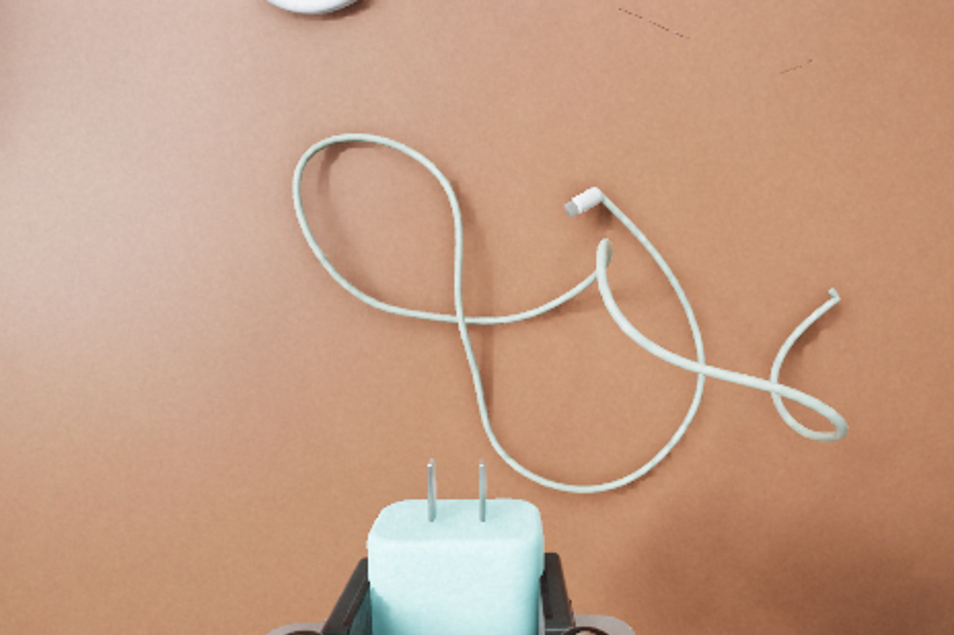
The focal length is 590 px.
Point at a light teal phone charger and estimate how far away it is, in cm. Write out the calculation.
Pixel: (482, 609)
Edges: (370, 596), (538, 596)
Apparent size = 538 - 370 = 168 px
True size ≈ 4.0 cm
Depth = focal length × true size / apparent size = 590 × 4.0 / 168 = 14.0 cm
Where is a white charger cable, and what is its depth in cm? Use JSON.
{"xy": [595, 198], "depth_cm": 27.2}
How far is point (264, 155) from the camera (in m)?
0.278
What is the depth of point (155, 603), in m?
0.313
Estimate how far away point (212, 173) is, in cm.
27.8
